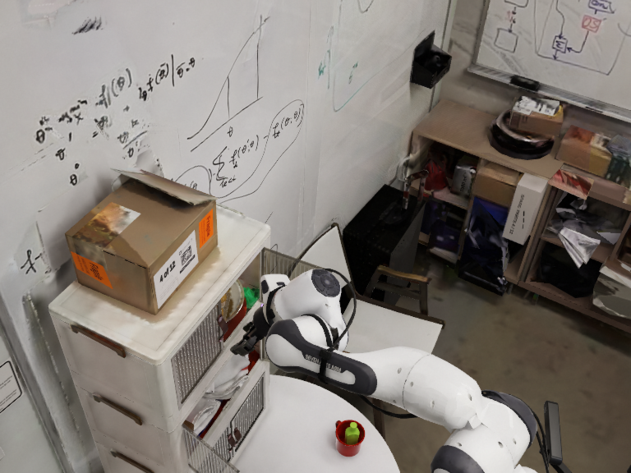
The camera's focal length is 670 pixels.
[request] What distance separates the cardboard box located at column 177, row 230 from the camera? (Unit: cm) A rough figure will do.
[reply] 143 centimeters.
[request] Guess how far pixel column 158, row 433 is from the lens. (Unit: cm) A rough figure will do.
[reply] 160 centimeters.
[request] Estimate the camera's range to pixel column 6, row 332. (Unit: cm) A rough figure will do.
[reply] 149 centimeters.
